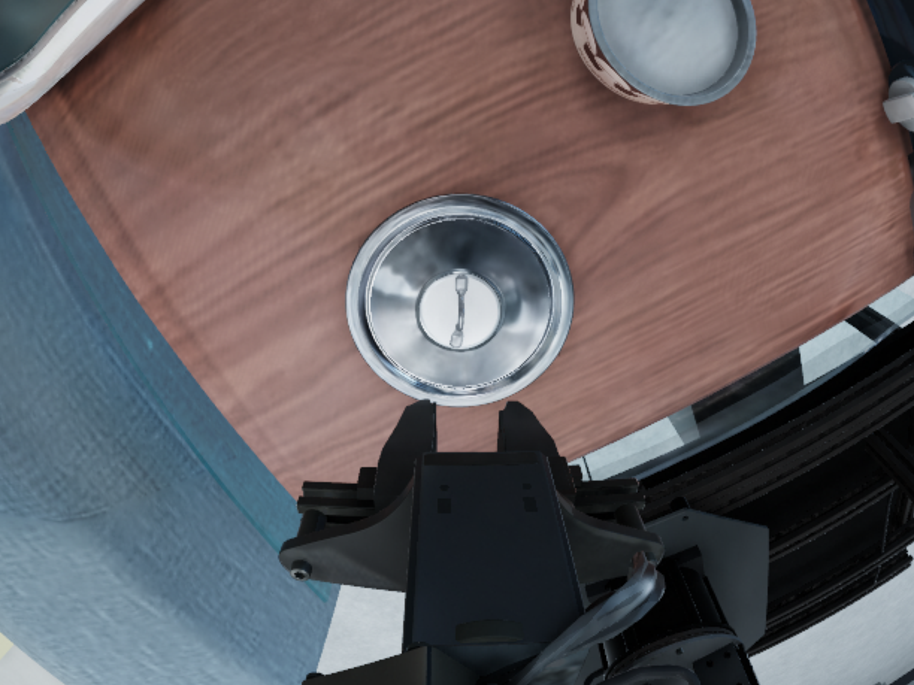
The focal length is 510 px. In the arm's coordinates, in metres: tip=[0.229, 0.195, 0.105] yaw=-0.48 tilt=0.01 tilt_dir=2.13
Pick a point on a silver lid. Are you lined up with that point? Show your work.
Silver lid: at (501, 297)
Going straight down, the gripper lands at: (463, 356)
Error right in the image ≈ 0.016 m
Error up in the image ≈ 0.028 m
Image right, in the arm's axes = (cos(yaw), sin(yaw)) = (cos(-0.48), sin(-0.48)) = (0.887, -0.462)
Image up, in the arm's axes = (-sin(yaw), cos(yaw)) = (0.462, 0.887)
Move = error right * image right + error up * image up = 0.016 * (0.887, -0.462) + 0.028 * (0.462, 0.887) = (0.027, 0.017) m
New position = tip + move = (0.229, 0.195) + (0.027, 0.017) = (0.256, 0.212) m
Length of the move = sqrt(0.027^2 + 0.017^2) = 0.032 m
Lined up (within 0.02 m)? 0.032 >= 0.02, so no
